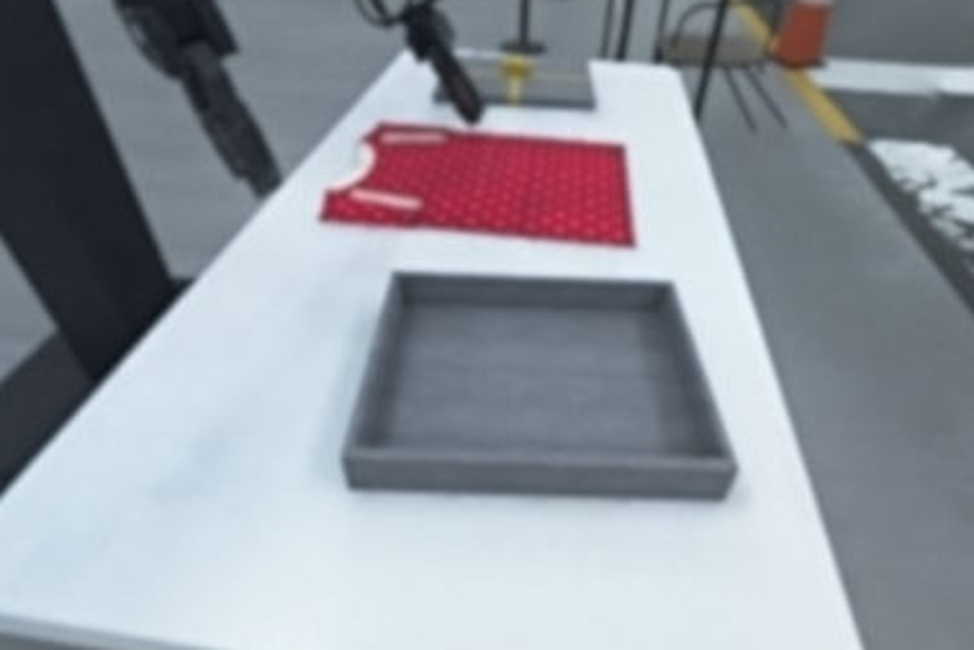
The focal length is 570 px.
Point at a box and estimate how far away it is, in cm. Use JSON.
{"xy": [597, 407], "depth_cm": 49.5}
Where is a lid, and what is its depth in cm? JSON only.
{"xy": [522, 86], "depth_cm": 106.4}
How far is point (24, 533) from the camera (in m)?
0.396
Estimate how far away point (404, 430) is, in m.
0.469
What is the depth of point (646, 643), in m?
0.355
